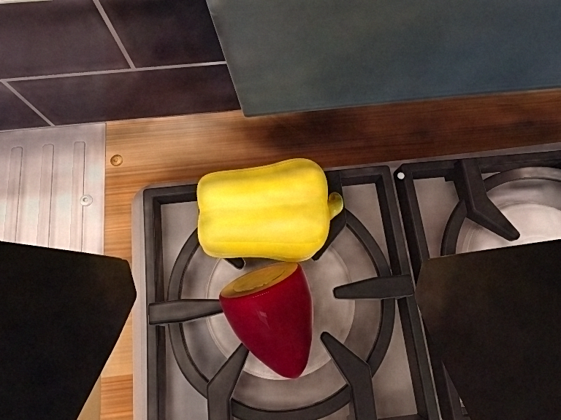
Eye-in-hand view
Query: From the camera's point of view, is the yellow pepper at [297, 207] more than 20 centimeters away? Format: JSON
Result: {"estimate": false}
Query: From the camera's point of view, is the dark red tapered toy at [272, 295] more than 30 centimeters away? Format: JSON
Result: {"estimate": false}
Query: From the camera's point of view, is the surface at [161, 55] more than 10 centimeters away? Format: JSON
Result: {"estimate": true}
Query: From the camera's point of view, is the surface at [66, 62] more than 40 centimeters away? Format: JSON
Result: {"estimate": false}
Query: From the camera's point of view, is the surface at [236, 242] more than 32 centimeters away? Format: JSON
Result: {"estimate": false}
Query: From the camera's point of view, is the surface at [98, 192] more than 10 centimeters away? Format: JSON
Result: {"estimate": true}
